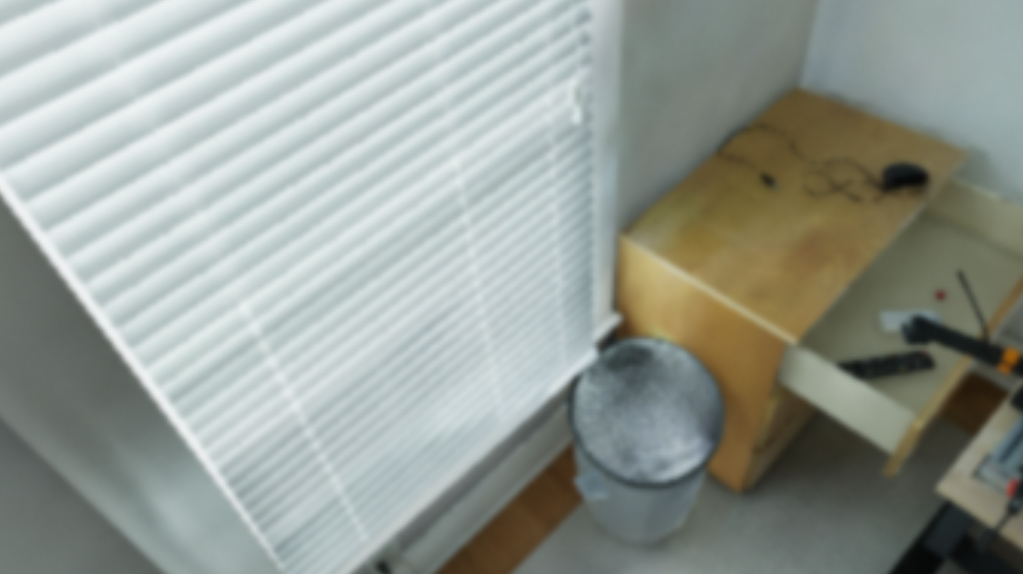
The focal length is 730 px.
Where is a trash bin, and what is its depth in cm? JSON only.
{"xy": [670, 416], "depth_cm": 178.4}
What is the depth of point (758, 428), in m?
1.833
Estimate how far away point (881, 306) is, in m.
1.818
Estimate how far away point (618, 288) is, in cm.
197.8
